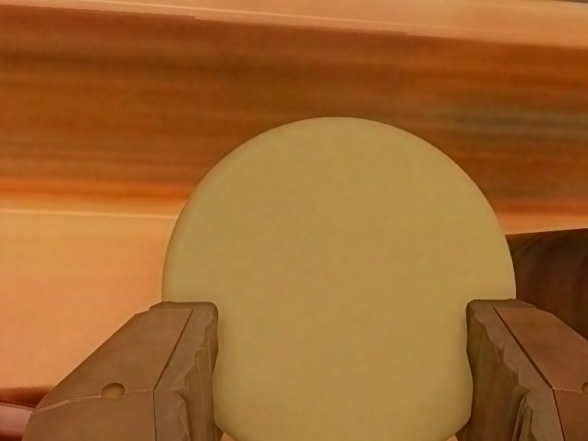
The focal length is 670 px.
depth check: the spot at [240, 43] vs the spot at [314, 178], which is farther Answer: The spot at [240, 43] is further.
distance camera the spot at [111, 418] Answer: I'd estimate 8.6 centimetres.
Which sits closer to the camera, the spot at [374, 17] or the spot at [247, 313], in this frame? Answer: The spot at [247, 313] is in front.
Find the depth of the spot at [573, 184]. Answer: Approximately 26.1 centimetres.
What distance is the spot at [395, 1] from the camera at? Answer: I'd estimate 15.9 centimetres.
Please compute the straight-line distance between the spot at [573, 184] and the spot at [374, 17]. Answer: My estimate is 14.1 centimetres.
